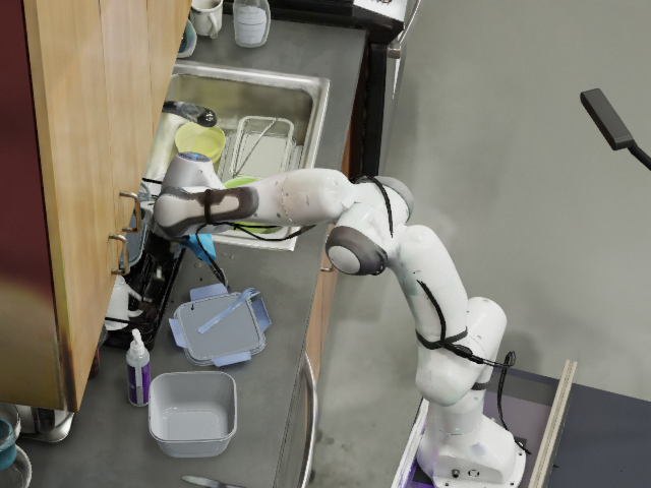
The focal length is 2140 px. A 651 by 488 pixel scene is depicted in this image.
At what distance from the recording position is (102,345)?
4482mm

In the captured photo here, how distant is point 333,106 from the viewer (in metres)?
5.00

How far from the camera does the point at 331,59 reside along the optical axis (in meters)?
5.10

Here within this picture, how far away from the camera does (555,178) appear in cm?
605.5

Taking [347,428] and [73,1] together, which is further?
[347,428]

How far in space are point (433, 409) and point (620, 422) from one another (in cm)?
49.1

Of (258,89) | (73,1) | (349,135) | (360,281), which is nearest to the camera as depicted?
(73,1)

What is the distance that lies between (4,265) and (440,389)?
988mm

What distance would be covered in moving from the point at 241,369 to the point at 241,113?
872mm

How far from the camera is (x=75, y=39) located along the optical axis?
332.9 centimetres

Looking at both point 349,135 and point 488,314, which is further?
point 349,135

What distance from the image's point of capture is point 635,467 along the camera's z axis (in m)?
4.45

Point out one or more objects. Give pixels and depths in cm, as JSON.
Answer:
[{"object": "container lid", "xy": [245, 318], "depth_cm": 454.0}, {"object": "plastic food container", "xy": [175, 416], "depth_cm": 437.7}, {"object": "cabinet door", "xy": [77, 169], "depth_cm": 347.3}, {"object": "purple pump bottle", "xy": [141, 372], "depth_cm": 430.8}]

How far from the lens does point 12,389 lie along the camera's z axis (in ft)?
12.21

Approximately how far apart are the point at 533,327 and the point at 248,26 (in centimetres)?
121.1

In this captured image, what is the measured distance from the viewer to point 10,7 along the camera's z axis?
3045 millimetres

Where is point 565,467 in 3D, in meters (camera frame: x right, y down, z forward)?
(0.498, 0.464, 4.444)

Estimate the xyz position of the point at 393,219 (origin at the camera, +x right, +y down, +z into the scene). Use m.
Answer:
(0.127, -0.047, 4.027)
